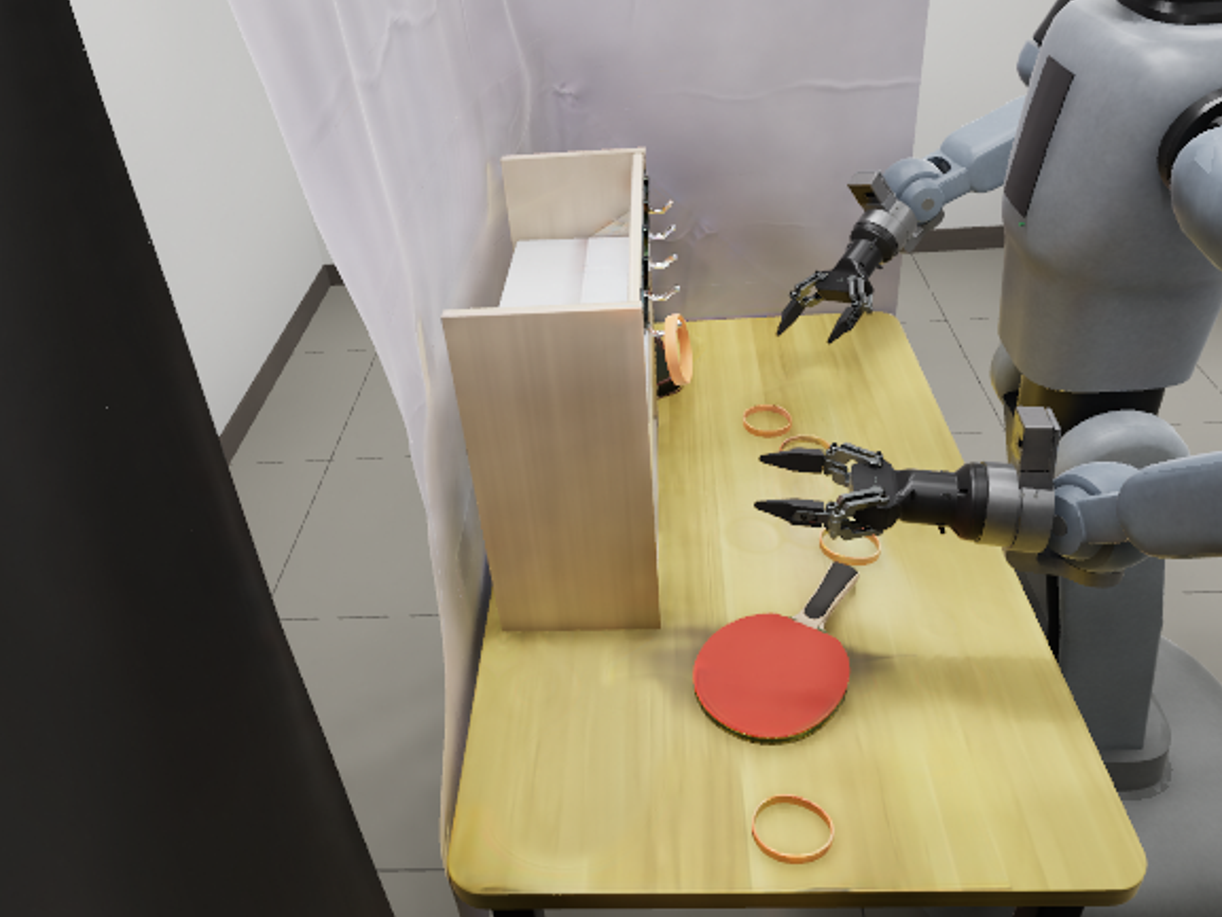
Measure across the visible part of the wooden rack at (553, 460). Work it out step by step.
Actual size: about 56.7 cm
Edges: (557, 152), (566, 630)
Size in pixels = sqrt((566 - 557)^2 + (630 - 152)^2) = 478 px
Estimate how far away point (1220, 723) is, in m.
1.480
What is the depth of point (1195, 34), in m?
0.844
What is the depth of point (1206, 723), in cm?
148.0
